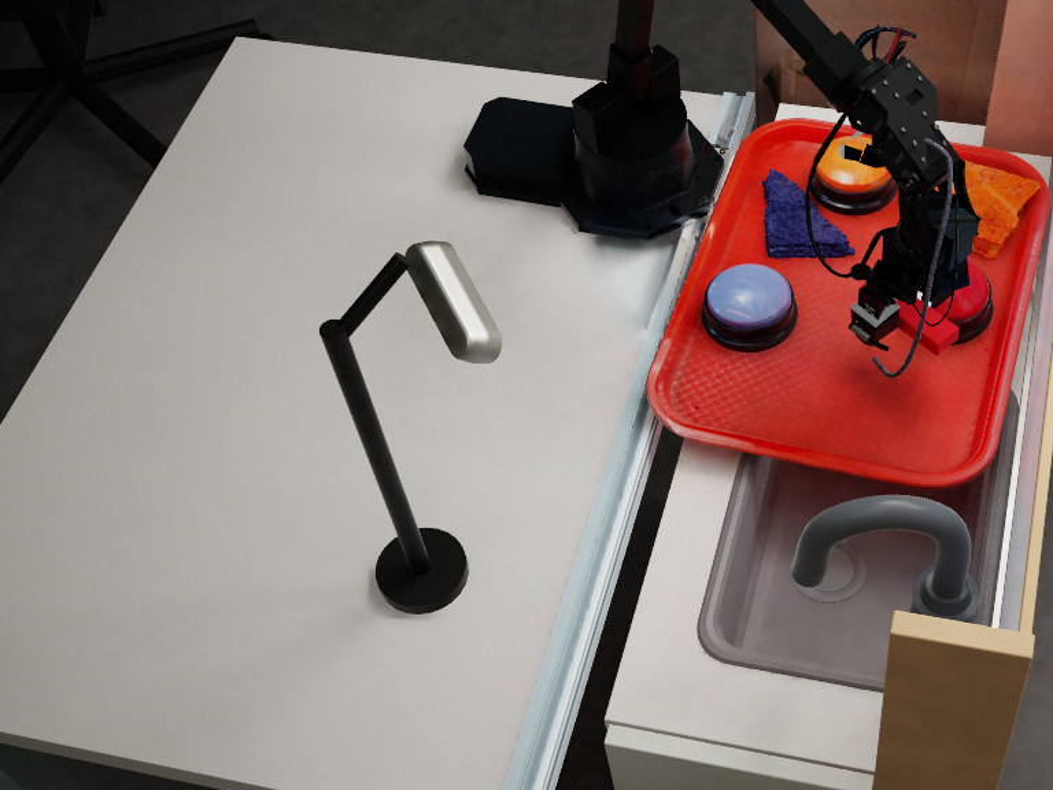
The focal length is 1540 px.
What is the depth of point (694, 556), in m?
1.19
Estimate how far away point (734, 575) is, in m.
1.19
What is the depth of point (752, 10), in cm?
271.0
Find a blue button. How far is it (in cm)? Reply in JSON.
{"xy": [769, 313], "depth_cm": 127.2}
